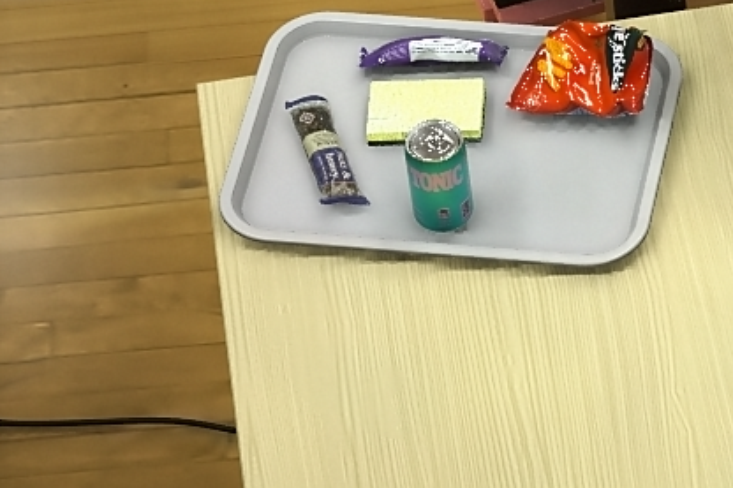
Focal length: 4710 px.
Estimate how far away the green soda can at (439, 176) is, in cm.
458.6
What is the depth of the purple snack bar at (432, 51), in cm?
467.8
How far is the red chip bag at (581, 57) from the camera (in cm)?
460.8
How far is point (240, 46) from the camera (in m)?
5.693
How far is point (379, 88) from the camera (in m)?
4.589
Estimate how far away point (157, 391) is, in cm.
529.5
